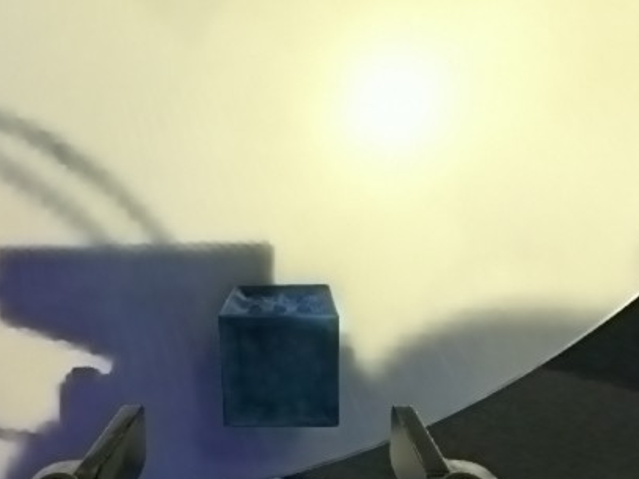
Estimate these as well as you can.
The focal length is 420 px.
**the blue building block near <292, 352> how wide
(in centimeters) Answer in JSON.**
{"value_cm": 5}

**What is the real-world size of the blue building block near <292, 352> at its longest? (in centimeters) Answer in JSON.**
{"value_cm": 7}

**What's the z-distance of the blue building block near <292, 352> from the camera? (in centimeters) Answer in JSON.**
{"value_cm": 19}

